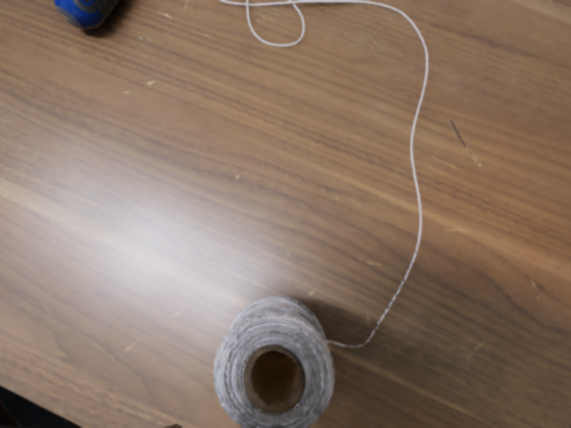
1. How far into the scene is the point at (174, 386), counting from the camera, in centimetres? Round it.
25 cm.
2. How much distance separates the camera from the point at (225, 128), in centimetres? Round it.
27 cm.
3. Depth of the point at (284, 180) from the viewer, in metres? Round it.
0.27 m.
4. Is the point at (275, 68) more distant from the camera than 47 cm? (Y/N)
N.
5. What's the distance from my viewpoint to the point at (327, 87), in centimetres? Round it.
28 cm.
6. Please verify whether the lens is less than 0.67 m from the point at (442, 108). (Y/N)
Y.
